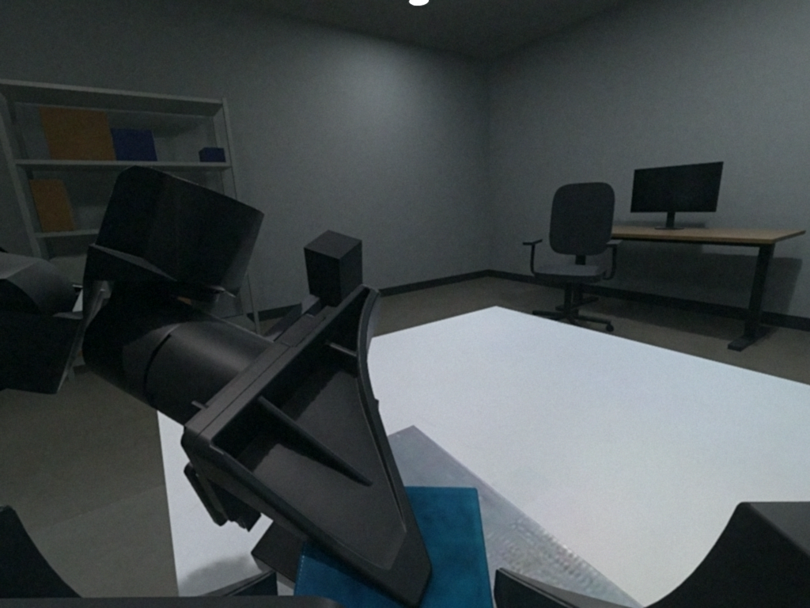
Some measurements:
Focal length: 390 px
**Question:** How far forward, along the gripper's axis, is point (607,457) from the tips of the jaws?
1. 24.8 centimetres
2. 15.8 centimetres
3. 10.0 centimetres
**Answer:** 1

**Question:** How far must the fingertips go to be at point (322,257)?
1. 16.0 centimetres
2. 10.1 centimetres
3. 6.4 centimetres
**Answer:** 1

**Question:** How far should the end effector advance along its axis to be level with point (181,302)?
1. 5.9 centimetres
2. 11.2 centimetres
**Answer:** 2

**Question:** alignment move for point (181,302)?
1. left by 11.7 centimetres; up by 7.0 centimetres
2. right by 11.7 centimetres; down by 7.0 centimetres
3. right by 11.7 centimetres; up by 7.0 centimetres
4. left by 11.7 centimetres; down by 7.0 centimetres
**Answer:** 1

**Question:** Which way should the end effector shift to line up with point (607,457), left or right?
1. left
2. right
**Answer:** 2

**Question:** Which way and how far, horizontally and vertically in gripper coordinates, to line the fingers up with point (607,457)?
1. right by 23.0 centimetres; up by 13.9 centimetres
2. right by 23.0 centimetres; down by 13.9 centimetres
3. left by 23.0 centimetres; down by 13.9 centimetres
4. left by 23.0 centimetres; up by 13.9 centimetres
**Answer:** 2

